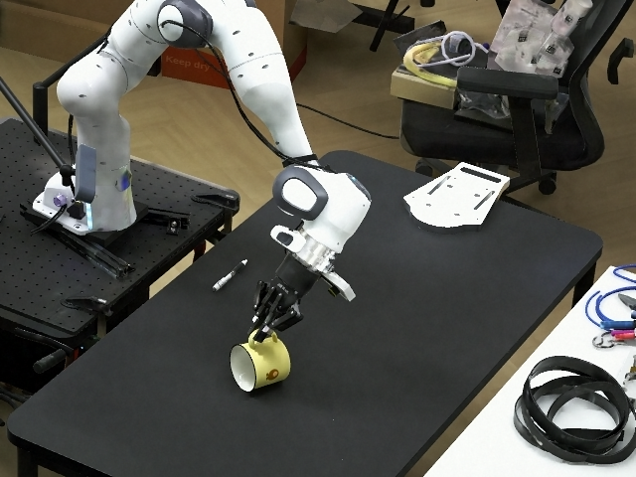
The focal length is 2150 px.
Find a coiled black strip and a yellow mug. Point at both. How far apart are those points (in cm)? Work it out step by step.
Coiled black strip: pixel (574, 442), depth: about 404.8 cm
Yellow mug: pixel (251, 369), depth: about 418.3 cm
Gap in the image plane: about 62.7 cm
Depth gap = 418.3 - 404.8 = 13.5 cm
Total distance = sqrt(gap in the image plane^2 + depth gap^2) = sqrt(62.7^2 + 13.5^2) = 64.1 cm
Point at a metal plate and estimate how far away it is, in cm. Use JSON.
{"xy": [445, 207], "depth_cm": 474.1}
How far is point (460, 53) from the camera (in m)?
5.847
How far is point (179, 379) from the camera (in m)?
4.166
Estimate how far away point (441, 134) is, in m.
5.716
